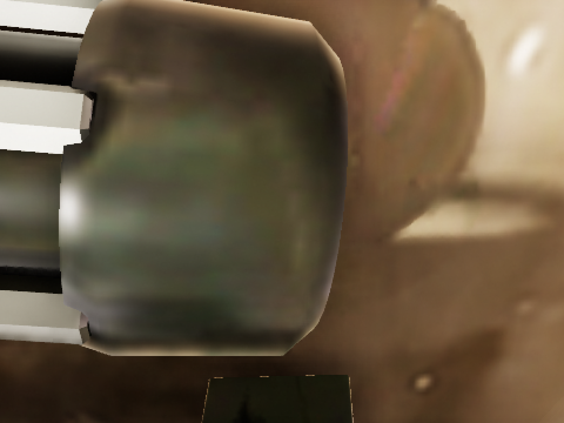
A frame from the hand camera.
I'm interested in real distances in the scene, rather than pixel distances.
(1) Please compute the straight-line distance between the spot at x=199, y=416 and the spot at x=291, y=257.
Solution: My estimate is 64mm.
(2) Which would the camera see as farther away: the spot at x=80, y=194 or the spot at x=418, y=66?
Solution: That would be the spot at x=418, y=66.
(3) Say how far the spot at x=8, y=227 is from the spot at x=418, y=66.
Solution: roughly 58mm
